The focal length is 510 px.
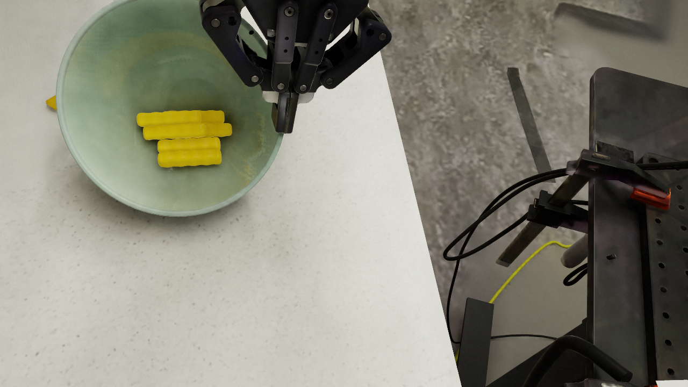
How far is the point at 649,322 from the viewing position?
45.7 cm

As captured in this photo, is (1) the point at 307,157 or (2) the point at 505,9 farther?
(2) the point at 505,9

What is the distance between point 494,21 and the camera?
2.029 m

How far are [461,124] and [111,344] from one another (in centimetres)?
149.1

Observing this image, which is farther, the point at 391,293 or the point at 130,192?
the point at 391,293

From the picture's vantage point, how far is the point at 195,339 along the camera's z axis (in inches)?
15.37

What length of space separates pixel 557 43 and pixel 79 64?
6.472ft

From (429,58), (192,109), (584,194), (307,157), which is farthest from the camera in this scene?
(429,58)

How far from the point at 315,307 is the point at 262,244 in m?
0.072

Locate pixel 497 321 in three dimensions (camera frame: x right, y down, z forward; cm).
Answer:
(40.7, 33.9, 135.6)

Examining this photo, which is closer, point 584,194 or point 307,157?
point 307,157

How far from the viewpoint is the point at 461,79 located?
183.3 cm

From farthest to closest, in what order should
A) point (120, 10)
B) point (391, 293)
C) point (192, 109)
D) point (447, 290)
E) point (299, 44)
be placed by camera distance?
point (447, 290) > point (192, 109) > point (391, 293) > point (120, 10) > point (299, 44)

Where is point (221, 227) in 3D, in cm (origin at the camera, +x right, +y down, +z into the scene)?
(-10.6, 2.9, 44.4)

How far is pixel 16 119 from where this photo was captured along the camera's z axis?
0.484 meters

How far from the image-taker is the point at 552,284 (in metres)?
1.430

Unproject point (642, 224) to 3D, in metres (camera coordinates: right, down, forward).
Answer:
(0.299, 0.031, 0.515)

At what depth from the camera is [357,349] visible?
0.398 m

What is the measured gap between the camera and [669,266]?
1.585 ft

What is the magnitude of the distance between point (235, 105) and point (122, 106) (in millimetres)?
94

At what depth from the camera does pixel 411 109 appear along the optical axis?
1.734 meters

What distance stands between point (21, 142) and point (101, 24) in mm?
172

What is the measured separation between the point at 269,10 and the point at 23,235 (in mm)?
285
